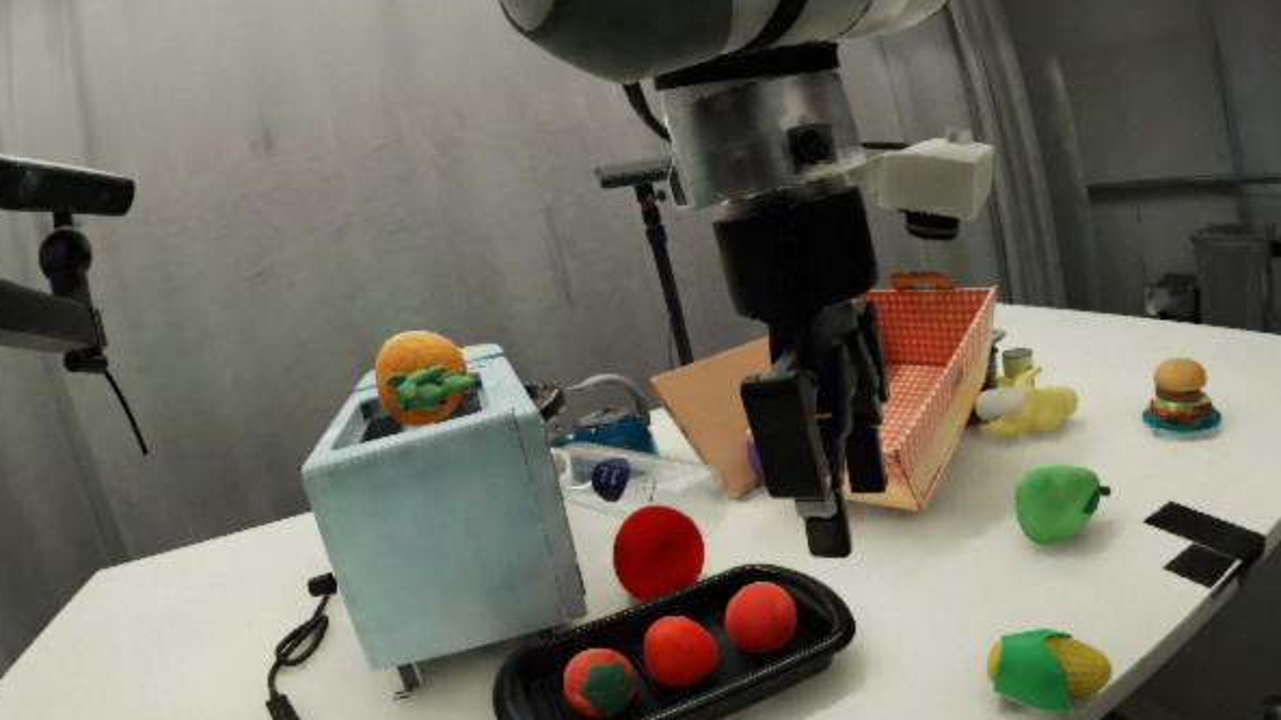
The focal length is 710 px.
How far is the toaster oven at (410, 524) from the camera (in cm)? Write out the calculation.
Actual size ≈ 18.3 cm
Opposite edges: (319, 534), (565, 509)
Size in pixels = sqrt((565 - 319)^2 + (534 - 509)^2) = 247 px
Depth = focal length * actual size / size in pixels = 710 * 18.3 / 247 = 52.6 cm
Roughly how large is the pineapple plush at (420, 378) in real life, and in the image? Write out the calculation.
Actual size ≈ 8.3 cm
Opposite edges: (385, 343), (452, 410)
Size in pixels = sqrt((452 - 385)^2 + (410 - 343)^2) = 95 px
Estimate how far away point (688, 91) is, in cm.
28.4
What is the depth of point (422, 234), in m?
1.484
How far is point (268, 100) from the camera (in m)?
1.357
